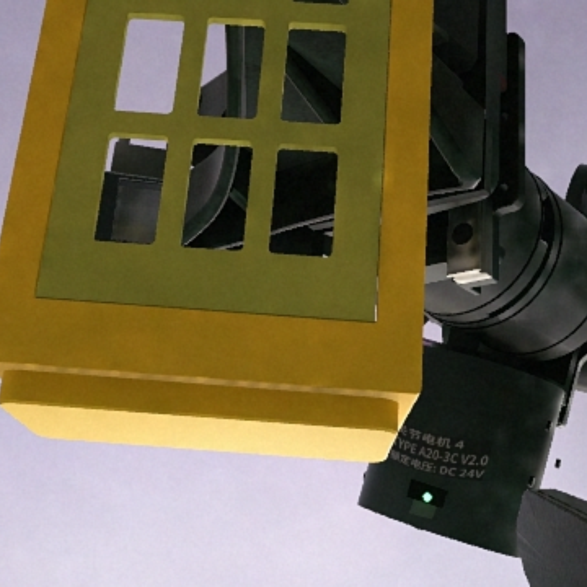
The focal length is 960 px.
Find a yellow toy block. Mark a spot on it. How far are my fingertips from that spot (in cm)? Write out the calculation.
Where the fingertips would meet: pixel (224, 486), depth ≈ 13.7 cm
Yellow toy block: pixel (297, 382), depth ≈ 13.4 cm
Ahead = object depth - fingertip depth = 13.4 - 13.7 = -0.3 cm
Right of the fingertips ≈ 1.0 cm
Down from the fingertips ≈ -1.5 cm
Straight-line distance = √(ahead² + right² + down²) = √((-0.3)² + 1.0² + (-1.5)²) = 1.8 cm
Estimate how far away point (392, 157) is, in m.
0.146
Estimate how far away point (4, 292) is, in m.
0.139
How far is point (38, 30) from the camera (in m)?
0.791
